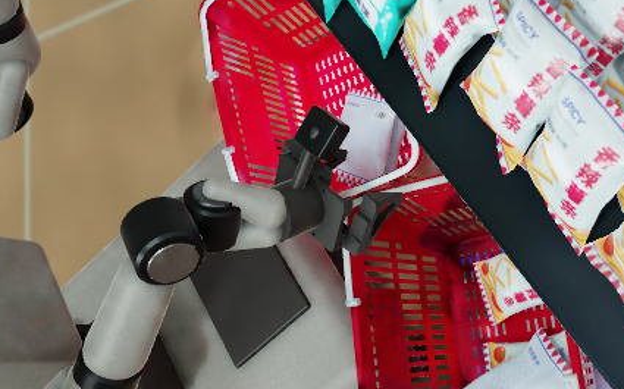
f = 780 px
Ranking the surface at column 44, row 306 and the surface at column 251, row 119 by distance from the camera, which comes out farther?
1) the surface at column 251, row 119
2) the surface at column 44, row 306
1)

How distant is the surface at column 232, row 360 from the surface at column 240, row 103?
1) 141.2 cm
2) 275.3 cm
3) 37.1 cm
4) 72.4 cm
3)

Give the depth of the surface at column 494, row 80 relative to the camera.
1) 33.0 cm
2) 15.9 cm
3) 7.7 cm
4) 68.6 cm
4)

Give me the depth of the surface at column 240, row 103.
1) 32.8 cm
2) 110.4 cm
3) 60.2 cm
4) 17.9 cm
2)

Find the distance between the surface at column 232, row 360 and the camera.
1) 59.3 cm
2) 115.9 cm
2)

